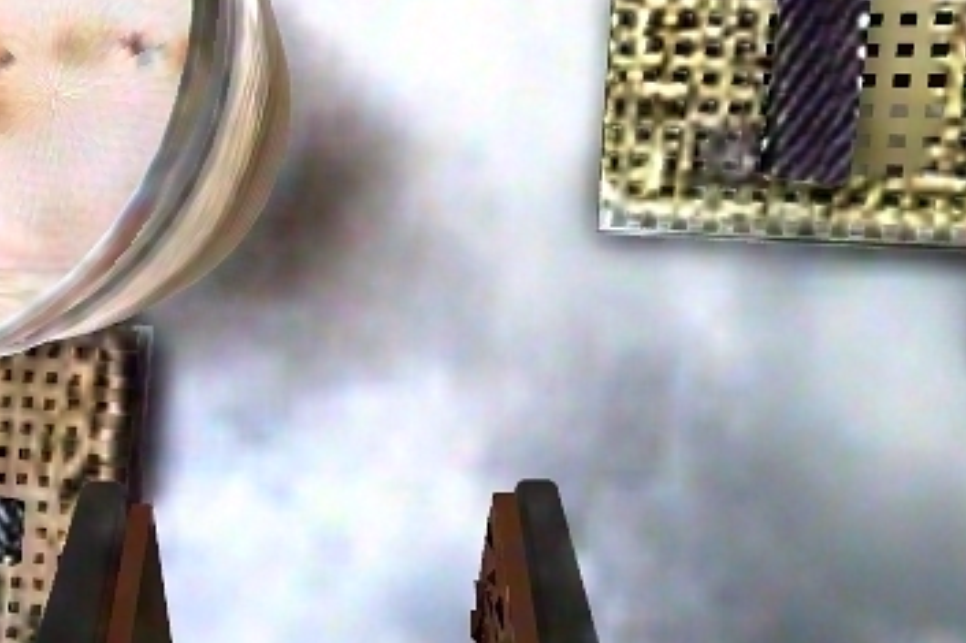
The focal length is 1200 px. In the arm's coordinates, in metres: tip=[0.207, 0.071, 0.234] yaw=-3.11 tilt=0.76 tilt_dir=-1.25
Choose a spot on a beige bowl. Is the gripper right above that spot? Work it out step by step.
Beige bowl: pixel (34, 9)
Going straight down, the gripper lands at: (531, 446)
Offset right in the picture ~ -0.124 m
Offset up in the picture ~ 0.114 m
Picture right, in the arm's axes = (cos(yaw), sin(yaw)) = (cos(-3.11), sin(-3.11)) = (-1.000, -0.032)
Picture up, in the arm's axes = (-sin(yaw), cos(yaw)) = (0.032, -1.000)
Move = offset right * picture right + offset up * picture up = -0.124 * (-1.000, -0.032) + 0.114 * (0.032, -1.000) = (0.128, -0.110) m
New position = tip + move = (0.207, 0.071) + (0.128, -0.110) = (0.335, -0.039) m
Length of the move = sqrt(0.128**2 + (-0.110)**2) = 0.169 m
Lined up (within 0.02 m)? 0.169 >= 0.02, so no
